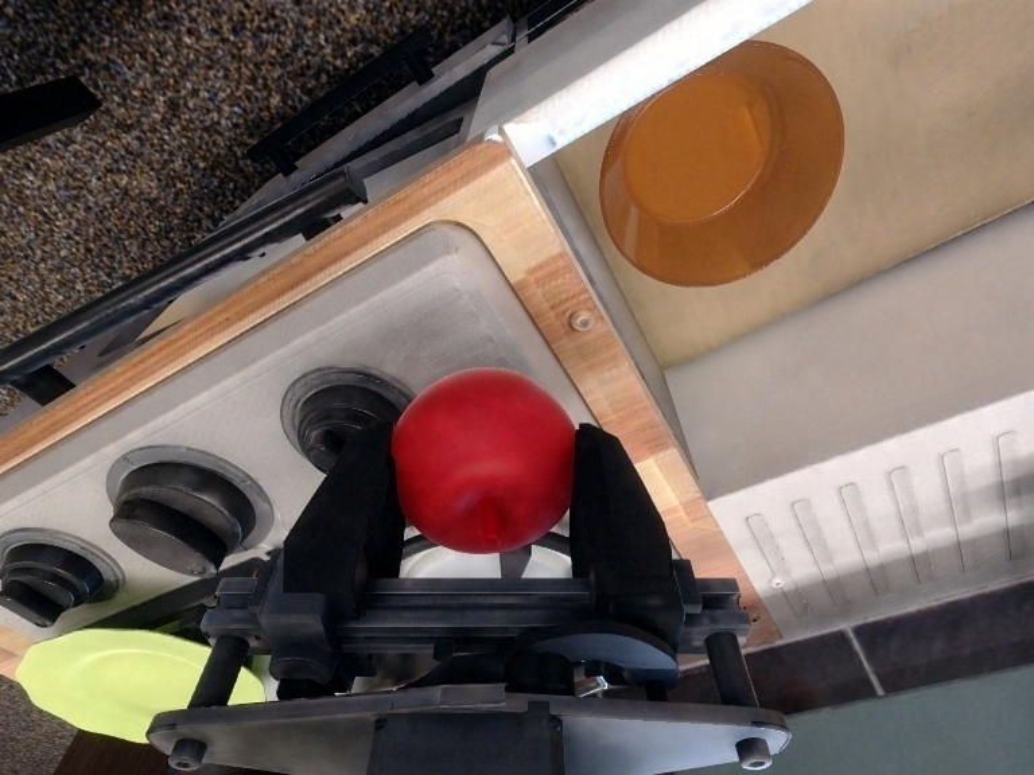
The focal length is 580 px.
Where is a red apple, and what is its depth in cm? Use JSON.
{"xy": [455, 452], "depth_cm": 11.9}
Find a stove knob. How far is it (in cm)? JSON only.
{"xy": [205, 505], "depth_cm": 20.2}
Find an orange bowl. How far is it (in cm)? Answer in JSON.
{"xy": [739, 131], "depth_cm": 23.3}
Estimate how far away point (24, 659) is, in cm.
23.5
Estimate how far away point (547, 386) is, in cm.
18.5
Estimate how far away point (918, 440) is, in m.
0.212
